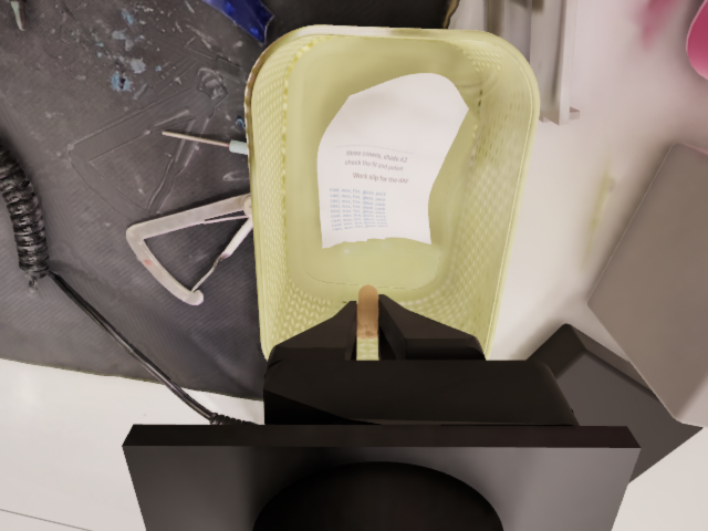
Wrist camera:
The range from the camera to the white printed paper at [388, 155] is 10 inches.
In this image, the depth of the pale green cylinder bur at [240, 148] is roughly 11 inches.
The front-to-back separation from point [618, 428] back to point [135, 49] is 6 inches.
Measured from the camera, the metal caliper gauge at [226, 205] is 12 inches away.
